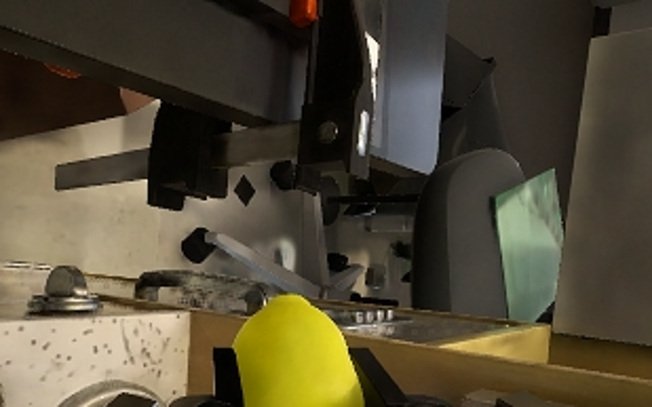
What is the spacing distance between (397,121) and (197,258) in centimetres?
84.9

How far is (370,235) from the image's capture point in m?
1.859

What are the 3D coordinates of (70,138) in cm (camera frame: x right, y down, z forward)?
(-44.6, -11.7, 93.1)

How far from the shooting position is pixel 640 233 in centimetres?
52.1

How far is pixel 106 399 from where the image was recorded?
0.328 m

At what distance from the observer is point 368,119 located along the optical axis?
0.242 meters

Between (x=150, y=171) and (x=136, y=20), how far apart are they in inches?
4.31

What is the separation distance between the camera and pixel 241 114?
9.72 inches

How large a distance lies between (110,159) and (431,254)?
682 mm

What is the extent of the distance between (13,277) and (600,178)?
49.8 cm

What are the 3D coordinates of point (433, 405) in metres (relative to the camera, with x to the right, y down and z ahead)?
(0.023, 0.046, 0.130)

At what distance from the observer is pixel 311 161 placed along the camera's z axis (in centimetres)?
23.9

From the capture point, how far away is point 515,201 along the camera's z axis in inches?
46.08

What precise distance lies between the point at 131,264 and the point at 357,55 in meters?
0.902

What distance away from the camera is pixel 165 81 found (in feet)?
0.672

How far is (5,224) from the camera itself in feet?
2.682

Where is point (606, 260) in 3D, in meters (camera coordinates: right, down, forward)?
(0.223, 0.053, 0.529)
